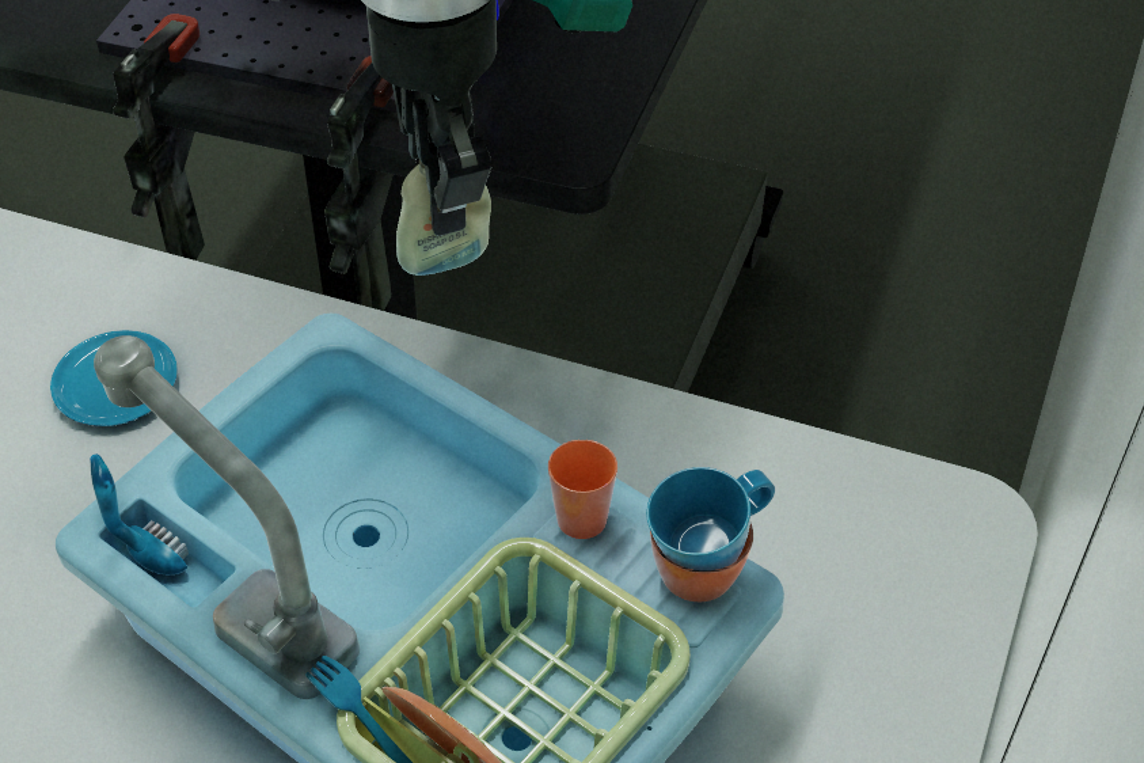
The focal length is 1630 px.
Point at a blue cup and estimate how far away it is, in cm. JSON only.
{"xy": [695, 530], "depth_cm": 96.2}
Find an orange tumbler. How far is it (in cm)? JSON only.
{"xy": [588, 485], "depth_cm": 100.4}
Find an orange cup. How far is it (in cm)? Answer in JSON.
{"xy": [706, 587], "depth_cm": 93.6}
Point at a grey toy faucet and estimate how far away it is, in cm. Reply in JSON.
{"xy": [284, 618], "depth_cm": 91.9}
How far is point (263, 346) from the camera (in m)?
1.270
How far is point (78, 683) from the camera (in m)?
1.085
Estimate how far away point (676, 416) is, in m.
1.187
